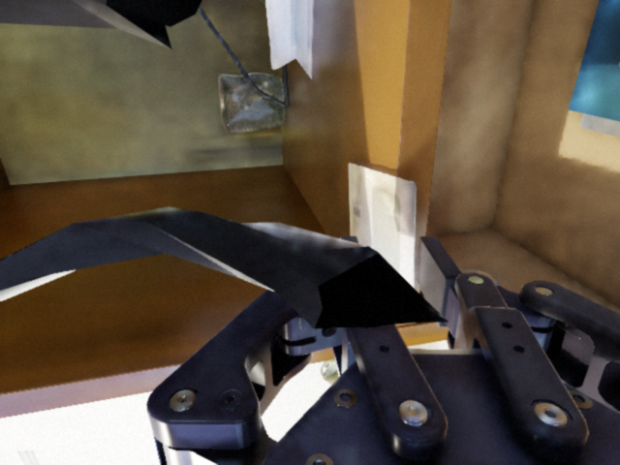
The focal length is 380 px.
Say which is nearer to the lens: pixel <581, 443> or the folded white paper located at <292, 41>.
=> pixel <581, 443>
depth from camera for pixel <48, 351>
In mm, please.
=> 204
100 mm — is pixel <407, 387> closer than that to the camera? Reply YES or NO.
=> YES
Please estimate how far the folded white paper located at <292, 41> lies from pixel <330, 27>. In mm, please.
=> 112
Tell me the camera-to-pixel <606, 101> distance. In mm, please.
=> 192
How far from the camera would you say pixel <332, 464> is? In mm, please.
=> 69
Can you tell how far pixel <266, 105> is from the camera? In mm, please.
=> 461
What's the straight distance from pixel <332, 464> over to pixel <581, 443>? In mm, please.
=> 44
